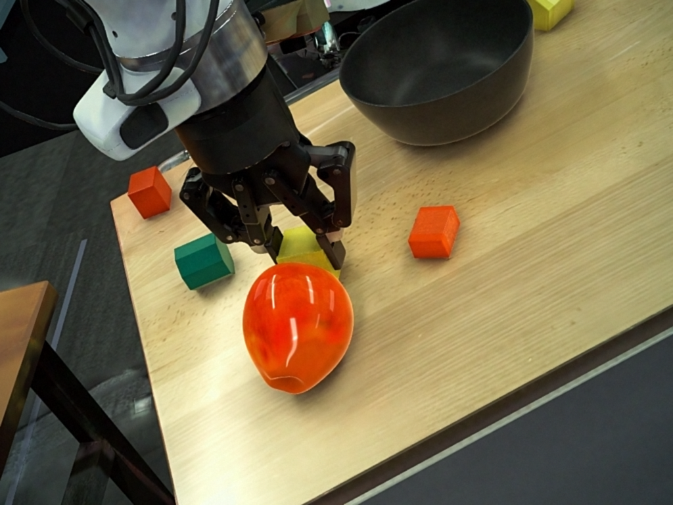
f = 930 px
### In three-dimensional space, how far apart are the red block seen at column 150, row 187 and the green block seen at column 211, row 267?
5.8 inches

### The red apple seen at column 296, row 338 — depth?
24.0 inches

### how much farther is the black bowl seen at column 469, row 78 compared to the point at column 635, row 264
8.7 inches

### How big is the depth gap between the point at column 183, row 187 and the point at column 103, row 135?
4.6 inches

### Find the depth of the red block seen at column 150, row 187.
33.8 inches

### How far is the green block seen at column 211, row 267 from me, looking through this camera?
29.5 inches

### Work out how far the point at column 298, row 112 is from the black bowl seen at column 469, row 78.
6.9 inches

